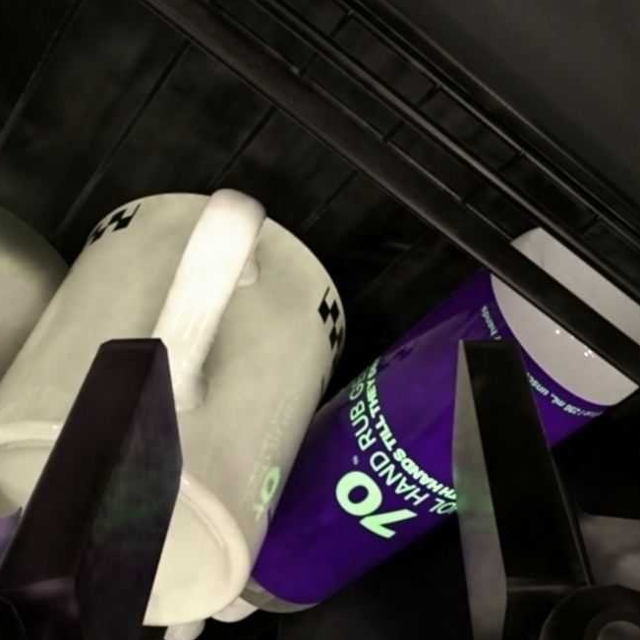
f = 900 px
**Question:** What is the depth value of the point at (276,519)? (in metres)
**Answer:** 0.265 m

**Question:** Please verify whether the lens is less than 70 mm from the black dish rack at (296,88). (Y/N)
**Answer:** N

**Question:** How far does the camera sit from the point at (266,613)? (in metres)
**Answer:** 0.446 m

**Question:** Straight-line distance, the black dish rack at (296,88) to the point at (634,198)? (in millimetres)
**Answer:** 166 mm

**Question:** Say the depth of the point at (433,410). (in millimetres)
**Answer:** 223 mm

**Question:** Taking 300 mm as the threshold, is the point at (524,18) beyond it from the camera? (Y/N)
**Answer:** N

